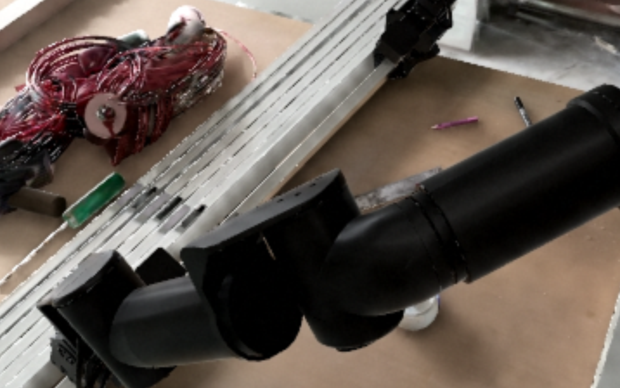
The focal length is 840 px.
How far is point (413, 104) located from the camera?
1.418 meters

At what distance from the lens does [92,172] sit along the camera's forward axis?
1.399 meters

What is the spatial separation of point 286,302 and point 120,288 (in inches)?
7.13

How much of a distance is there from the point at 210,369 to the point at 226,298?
501 mm

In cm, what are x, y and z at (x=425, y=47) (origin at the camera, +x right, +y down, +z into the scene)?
(18.3, -23.2, 131.6)

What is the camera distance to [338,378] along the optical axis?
1090mm

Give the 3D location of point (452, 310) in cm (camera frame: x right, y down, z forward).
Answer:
(19.3, 15.7, 113.7)

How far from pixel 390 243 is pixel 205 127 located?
82.4 cm

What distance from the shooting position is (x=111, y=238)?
4.089ft

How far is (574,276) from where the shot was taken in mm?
1150

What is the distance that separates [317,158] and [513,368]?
47.0 centimetres

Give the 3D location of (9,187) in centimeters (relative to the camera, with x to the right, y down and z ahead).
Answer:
(-47.9, -1.0, 133.9)

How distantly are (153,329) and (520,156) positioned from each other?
33.9 centimetres

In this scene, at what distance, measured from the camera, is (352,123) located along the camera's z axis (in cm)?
140.4

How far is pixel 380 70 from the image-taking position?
1.419 m

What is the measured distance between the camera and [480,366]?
107.7 cm

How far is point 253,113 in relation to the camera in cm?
138.3
